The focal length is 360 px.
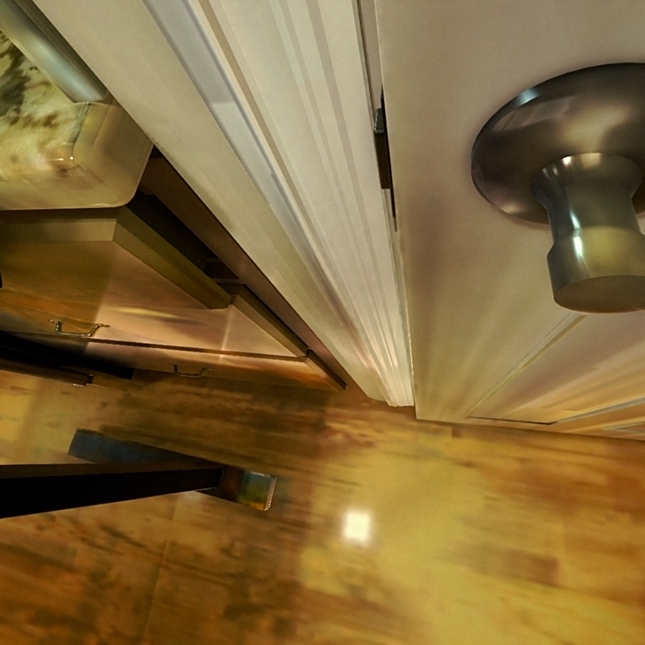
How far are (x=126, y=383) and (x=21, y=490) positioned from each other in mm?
776

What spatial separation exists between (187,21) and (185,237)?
21.6 cm

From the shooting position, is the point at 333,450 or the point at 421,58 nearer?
the point at 421,58

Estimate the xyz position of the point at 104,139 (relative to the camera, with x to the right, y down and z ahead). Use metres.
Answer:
(-0.099, -0.083, 0.163)

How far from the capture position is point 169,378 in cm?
115.9

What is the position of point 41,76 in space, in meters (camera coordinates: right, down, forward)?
(-0.143, -0.125, 0.183)

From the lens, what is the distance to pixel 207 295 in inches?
12.24

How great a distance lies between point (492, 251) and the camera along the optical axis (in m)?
0.161

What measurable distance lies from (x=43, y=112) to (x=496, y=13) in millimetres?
196

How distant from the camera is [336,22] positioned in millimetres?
115

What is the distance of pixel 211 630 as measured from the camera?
88.5 cm

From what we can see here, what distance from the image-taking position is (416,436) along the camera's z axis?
920mm

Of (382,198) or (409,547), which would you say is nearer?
(382,198)

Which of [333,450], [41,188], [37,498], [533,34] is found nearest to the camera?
[533,34]

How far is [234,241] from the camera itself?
28.2cm

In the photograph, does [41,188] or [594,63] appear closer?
[594,63]

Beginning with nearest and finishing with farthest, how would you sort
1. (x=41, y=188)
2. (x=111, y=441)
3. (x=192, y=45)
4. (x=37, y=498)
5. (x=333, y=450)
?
(x=192, y=45), (x=41, y=188), (x=37, y=498), (x=333, y=450), (x=111, y=441)

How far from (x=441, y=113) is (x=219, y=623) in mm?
1158

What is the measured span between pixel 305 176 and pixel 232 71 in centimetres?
5.7

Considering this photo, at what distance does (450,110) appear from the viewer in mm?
98

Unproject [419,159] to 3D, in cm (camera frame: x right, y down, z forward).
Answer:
(3.1, -5.2, 11.6)

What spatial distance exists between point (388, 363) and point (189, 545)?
2.726 ft

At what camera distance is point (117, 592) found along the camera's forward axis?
0.972m
